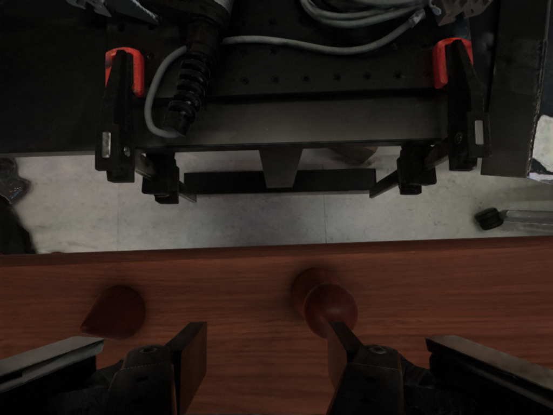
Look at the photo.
Along the gripper's pointing direction, how far is the fingertip plane from the brown pawn? Use a full sentence. In the gripper's forward direction, the gap from the tips to the brown pawn measures 73 millimetres.
Would the short wide brown cone located at (111, 318) remain out ahead of the end effector after it moves 150 millimetres forward? No
what's the side-to-side gap from the fingers to the brown pawn
Use a full sentence. The TCP must translate sideways to align with the brown pawn, by 29 millimetres to the right.
What left-right shift would put the TCP in line with the short wide brown cone located at (111, 318)? Use a full sentence. To line the gripper up with the short wide brown cone located at (111, 318), it needs to move 105 millimetres to the left.
Please estimate the fingertips' distance from the spot at (335, 104). Use a full sentence. From the fingertips, the distance to the spot at (335, 104) comes to 204 millimetres.
I'm aiming for the spot at (148, 115): left or right from here? Use a full sentence. Horizontally, the spot at (148, 115) is offset from the gripper to the left.
